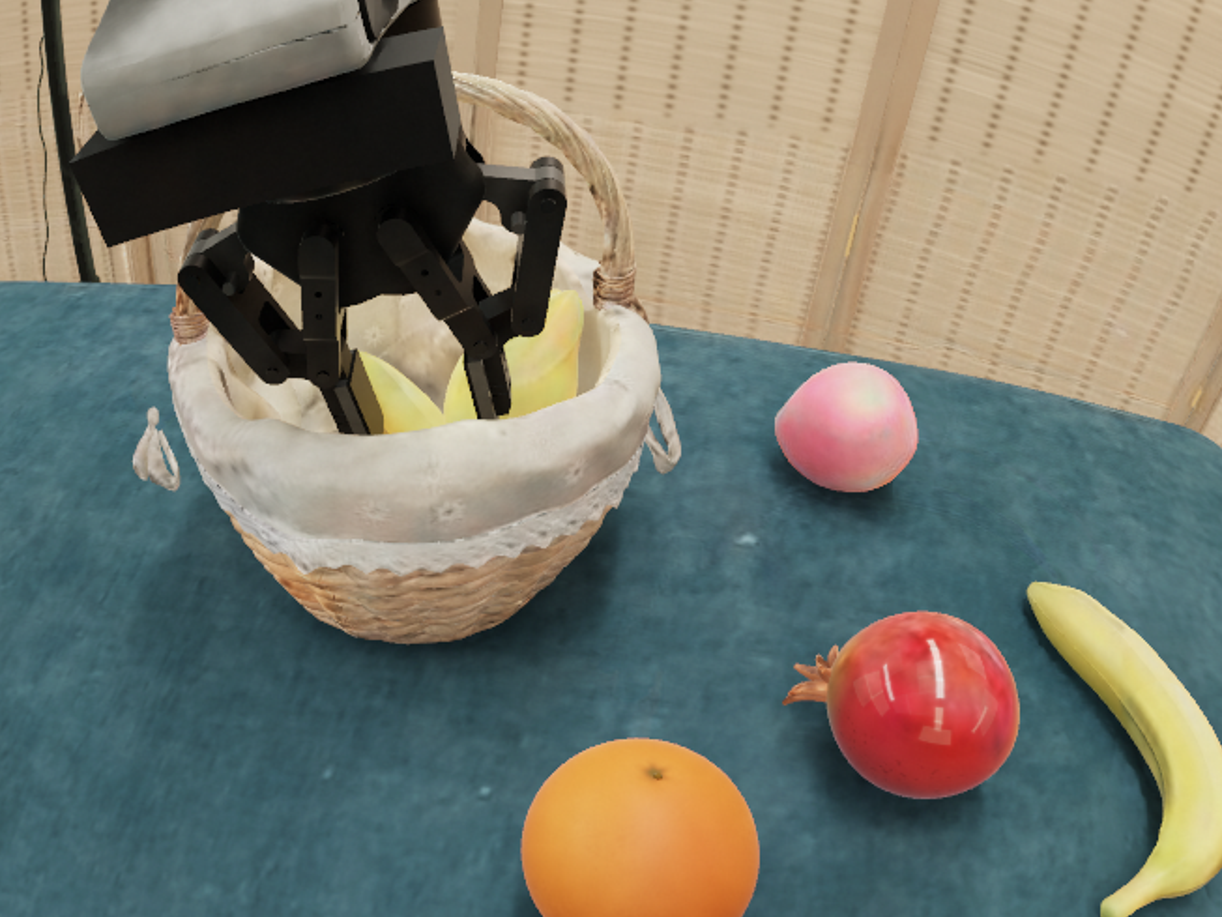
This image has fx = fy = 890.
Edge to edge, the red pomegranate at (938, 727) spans 8 centimetres.
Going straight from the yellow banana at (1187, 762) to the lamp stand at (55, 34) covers 108 centimetres.
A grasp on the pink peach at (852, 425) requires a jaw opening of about 7 centimetres.
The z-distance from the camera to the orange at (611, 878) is 25 centimetres.
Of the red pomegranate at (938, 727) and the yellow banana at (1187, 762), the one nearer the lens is the red pomegranate.
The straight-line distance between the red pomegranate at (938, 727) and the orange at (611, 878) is 13 centimetres.
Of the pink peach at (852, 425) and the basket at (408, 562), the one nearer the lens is the basket.
